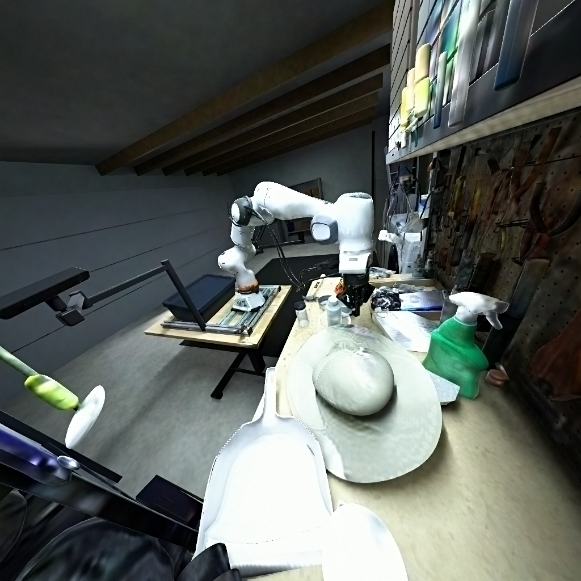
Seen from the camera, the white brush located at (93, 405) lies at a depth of 35.2 cm.
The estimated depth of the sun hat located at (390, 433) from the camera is 35.2 cm.
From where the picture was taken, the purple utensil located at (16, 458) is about 24.4 cm away.
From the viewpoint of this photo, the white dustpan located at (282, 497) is 34.8 cm away.
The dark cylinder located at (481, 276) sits 48.6 cm from the camera.
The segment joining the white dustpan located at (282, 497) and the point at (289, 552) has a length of 6.3 cm.
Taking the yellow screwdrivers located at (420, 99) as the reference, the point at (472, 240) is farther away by 29.0 cm.
